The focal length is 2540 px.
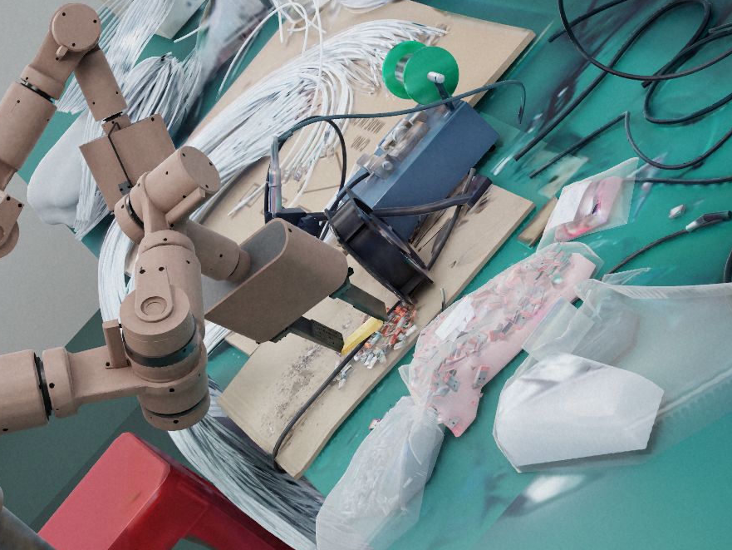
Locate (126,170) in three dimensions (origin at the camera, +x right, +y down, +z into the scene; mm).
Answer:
(-310, -134, 3287)

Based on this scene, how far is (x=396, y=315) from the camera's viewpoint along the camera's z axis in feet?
9.510

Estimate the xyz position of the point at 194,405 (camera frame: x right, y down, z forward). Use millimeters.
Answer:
(-161, 122, 2383)

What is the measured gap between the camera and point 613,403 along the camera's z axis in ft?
7.711

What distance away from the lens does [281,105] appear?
3572 millimetres

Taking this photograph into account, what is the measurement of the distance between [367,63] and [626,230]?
880mm

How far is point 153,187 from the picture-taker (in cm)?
257.9

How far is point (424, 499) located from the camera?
259.3cm

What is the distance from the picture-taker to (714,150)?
8.689 ft

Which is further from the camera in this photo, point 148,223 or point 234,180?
point 234,180

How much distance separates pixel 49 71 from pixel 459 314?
792 mm

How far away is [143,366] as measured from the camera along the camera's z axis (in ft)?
7.666

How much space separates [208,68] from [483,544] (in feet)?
5.433

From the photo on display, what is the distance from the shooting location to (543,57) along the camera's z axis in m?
3.119

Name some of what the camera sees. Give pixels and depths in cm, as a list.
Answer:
- clear plastic bag (716, 342): 229.9 cm
- yellow sponge (357, 334): 284.2 cm
- cable plug (700, 221): 255.4 cm

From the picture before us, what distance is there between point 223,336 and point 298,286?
1.620 ft

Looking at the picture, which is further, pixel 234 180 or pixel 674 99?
pixel 234 180

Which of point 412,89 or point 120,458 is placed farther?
point 120,458
